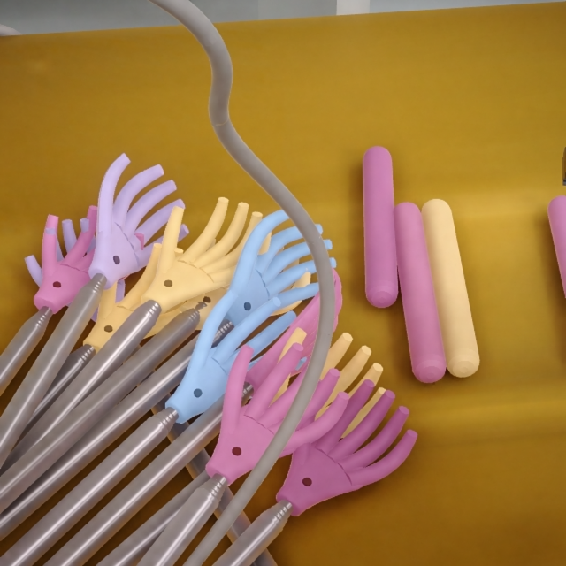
Query: Going by depth from the camera, is the pink-headed metal rod @ (317, 482) the nearer one relative to the grey cable @ (202, 30)? (Y/N)
Result: N.
Query: Give the depth of the silver rod @ (180, 326) relative to the camera.
Result: The silver rod @ (180, 326) sits about 26.3 inches away.
Query: If I'm looking through this camera, how far away is the lilac-headed rod @ (112, 260)?
Result: About 27.0 inches from the camera.
Query: From where the camera stands, is point (233, 537) or point (53, 250) closer?
Result: Point (233, 537).
